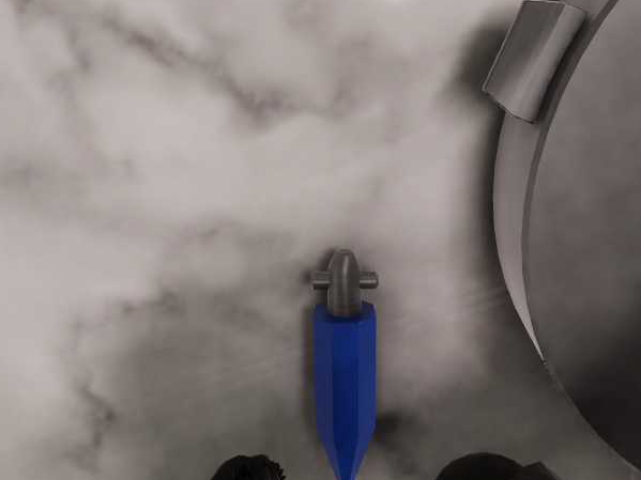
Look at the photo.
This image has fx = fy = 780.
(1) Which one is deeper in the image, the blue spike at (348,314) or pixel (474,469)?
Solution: the blue spike at (348,314)
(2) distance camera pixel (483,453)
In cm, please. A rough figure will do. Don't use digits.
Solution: fourteen centimetres
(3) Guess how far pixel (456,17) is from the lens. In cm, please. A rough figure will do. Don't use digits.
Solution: fifteen centimetres
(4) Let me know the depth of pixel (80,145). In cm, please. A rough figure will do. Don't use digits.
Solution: sixteen centimetres
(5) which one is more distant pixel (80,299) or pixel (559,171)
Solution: pixel (80,299)
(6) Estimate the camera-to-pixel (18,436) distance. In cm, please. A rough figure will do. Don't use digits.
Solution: eighteen centimetres
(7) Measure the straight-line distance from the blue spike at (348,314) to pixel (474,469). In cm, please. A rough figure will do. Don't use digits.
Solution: four centimetres
